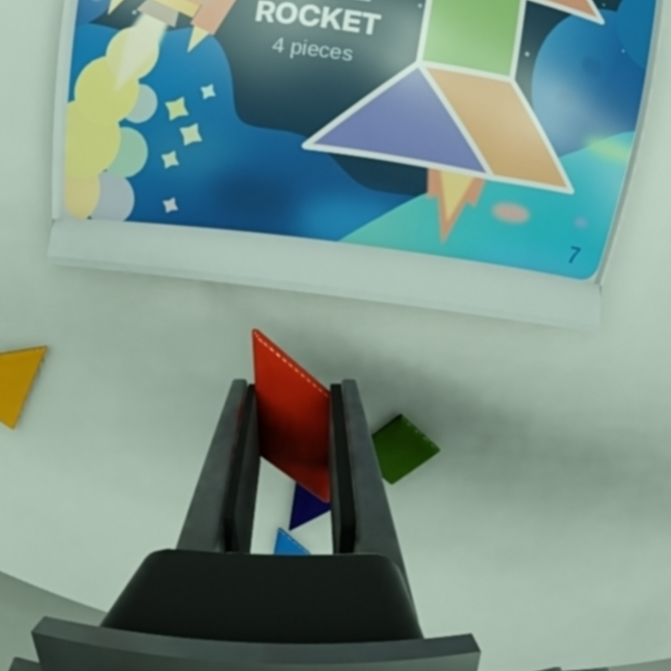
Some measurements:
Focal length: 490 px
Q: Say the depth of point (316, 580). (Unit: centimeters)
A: That's 3.6 cm.
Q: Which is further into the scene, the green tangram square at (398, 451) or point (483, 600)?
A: point (483, 600)
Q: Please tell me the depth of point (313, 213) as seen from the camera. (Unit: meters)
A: About 0.149 m.
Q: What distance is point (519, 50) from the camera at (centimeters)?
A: I'd say 12.7 cm.
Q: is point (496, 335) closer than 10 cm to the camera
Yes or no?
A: No
